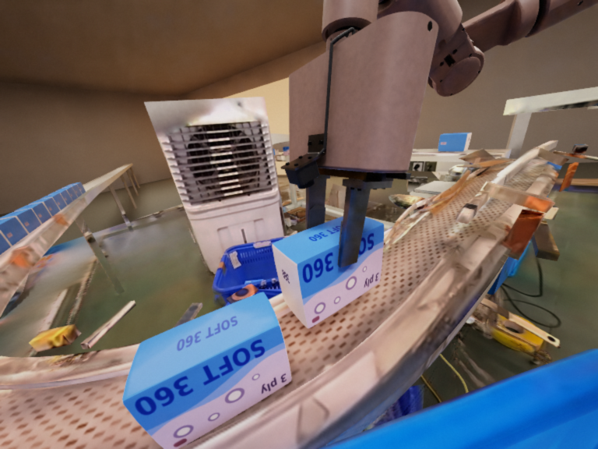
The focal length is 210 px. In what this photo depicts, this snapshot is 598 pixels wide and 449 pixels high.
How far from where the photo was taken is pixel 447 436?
0.122m

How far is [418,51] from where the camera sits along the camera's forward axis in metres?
0.132

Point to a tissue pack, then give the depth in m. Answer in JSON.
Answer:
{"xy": [26, 216], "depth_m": 0.874}

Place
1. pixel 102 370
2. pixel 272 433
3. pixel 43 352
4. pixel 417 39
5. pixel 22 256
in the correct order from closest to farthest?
pixel 417 39 → pixel 272 433 → pixel 102 370 → pixel 22 256 → pixel 43 352

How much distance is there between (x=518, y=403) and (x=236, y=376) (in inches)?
8.21

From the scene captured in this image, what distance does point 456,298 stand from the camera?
301 millimetres

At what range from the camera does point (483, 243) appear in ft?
1.309

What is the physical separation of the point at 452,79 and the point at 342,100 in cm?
29.0

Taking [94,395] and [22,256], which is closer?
[94,395]

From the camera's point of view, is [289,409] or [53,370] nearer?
[289,409]

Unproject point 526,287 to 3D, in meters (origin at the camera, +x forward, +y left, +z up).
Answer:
(1.281, -1.420, -0.391)

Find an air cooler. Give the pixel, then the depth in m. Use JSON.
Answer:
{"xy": [226, 191], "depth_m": 1.448}

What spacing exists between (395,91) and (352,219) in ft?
0.347

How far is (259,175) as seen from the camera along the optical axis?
151.8 centimetres

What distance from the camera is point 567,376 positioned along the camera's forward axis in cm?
14.2

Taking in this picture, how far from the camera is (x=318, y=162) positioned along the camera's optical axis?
204 mm

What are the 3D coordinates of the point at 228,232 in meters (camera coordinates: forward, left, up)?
(1.544, 0.529, -0.061)

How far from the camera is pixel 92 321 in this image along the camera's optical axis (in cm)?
142.6

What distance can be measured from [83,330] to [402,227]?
2008 mm
